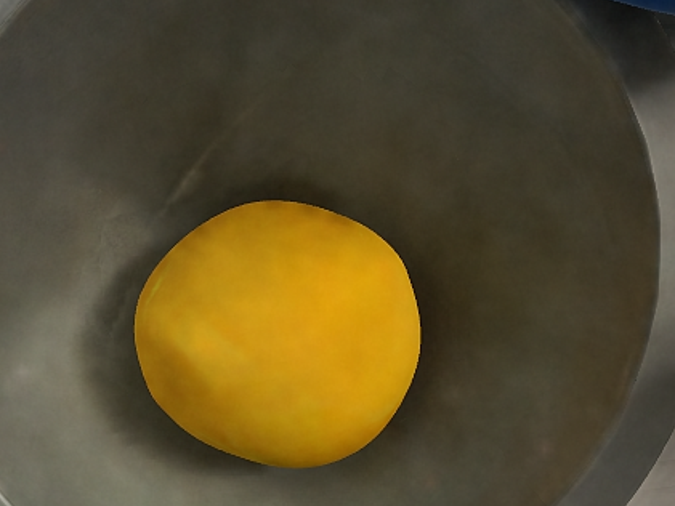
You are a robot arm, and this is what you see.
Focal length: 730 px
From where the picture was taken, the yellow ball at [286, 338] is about 0.142 meters away.
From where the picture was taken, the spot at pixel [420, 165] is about 0.188 meters away.
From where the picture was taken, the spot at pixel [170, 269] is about 0.155 meters away.
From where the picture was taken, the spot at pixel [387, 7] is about 0.165 meters away.
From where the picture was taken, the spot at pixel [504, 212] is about 0.180 meters away.
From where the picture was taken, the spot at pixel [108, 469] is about 0.165 meters away.
